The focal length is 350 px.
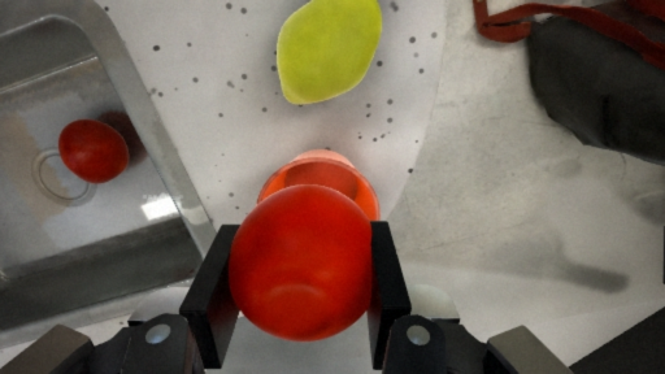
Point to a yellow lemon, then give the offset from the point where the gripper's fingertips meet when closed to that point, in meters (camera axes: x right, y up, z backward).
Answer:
(331, 52), offset (0.008, 0.074, -0.022)

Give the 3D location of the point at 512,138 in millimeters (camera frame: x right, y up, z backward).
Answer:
(394, 107, -769)

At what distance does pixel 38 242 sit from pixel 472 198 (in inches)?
30.64

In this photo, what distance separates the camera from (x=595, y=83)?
0.527 m

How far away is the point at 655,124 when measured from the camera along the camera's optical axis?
0.447 m

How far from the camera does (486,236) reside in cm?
85.8

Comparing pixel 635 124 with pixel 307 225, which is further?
pixel 635 124

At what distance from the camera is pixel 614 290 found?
2.995 feet

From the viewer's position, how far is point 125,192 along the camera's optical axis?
0.278 m

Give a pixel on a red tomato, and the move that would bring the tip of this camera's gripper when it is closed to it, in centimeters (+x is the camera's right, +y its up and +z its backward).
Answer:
[327, 264], offset (0.7, 0.2, 3.3)

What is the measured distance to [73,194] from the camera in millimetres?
278

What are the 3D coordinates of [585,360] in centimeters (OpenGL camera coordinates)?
(71.8, -49.3, -99.8)

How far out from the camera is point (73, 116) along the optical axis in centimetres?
25.6

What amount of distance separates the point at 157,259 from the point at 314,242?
0.219 metres

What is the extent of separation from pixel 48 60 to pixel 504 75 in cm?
74.6

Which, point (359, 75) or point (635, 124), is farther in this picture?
point (635, 124)

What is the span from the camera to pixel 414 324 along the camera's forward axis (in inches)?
2.88

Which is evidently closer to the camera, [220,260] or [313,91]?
[220,260]

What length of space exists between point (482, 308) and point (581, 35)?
67.2 cm
